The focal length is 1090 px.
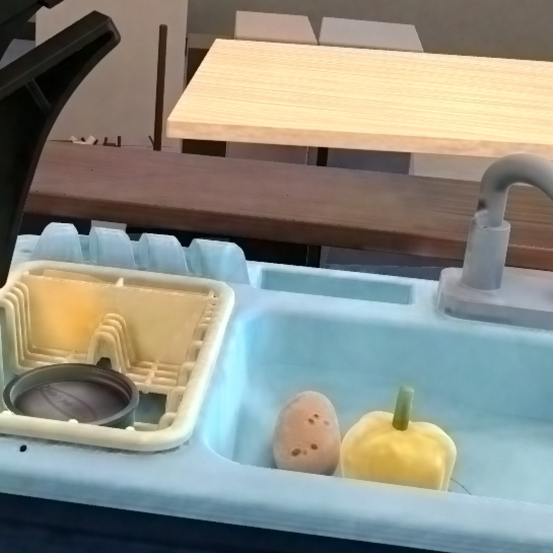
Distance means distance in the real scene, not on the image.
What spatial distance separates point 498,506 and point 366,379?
18.6 cm

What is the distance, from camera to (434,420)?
62.6 cm

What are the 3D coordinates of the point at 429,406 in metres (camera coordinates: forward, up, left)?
(0.630, -0.074, -0.088)

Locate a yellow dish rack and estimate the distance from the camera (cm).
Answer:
(118, 312), 61.8 cm

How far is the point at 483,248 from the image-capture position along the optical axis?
2.075 ft

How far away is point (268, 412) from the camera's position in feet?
2.029

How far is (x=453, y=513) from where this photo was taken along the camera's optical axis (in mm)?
446

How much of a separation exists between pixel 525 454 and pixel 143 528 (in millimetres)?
232

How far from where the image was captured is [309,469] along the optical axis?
530mm

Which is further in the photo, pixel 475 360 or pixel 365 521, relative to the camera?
pixel 475 360

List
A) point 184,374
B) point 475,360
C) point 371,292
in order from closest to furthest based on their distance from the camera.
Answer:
point 184,374 < point 475,360 < point 371,292

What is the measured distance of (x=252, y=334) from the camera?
62.0cm

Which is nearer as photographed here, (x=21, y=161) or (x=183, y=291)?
(x=21, y=161)

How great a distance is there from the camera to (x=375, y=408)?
62.8cm

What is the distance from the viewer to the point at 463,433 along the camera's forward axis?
61.9cm

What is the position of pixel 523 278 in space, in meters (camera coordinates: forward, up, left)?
(0.665, -0.001, -0.150)

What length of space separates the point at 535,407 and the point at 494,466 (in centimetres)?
5.4

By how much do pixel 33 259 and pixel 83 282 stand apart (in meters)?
0.057
